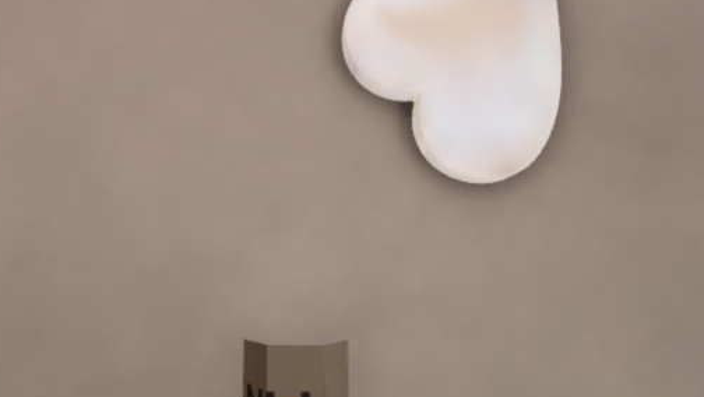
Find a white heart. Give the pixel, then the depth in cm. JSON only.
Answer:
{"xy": [486, 32], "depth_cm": 19.6}

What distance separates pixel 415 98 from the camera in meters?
0.193

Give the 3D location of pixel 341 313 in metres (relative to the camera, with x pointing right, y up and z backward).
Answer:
(-0.004, -0.042, -0.181)

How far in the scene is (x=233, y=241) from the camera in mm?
181

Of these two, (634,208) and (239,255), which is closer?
(239,255)

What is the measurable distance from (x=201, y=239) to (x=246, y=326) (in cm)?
3.5

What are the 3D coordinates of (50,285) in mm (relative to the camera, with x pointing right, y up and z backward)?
(-109, -32, -170)

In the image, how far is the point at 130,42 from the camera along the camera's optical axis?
0.188m

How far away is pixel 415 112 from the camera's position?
0.190 m

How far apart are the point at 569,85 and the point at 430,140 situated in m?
0.062

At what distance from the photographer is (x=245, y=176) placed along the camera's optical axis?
0.185 m

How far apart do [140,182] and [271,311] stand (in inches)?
2.69

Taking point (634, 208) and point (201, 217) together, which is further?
point (634, 208)

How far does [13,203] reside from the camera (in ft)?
0.567

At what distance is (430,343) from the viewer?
183 mm

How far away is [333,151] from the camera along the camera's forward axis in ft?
0.625

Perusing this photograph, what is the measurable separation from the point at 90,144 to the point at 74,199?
0.021 meters
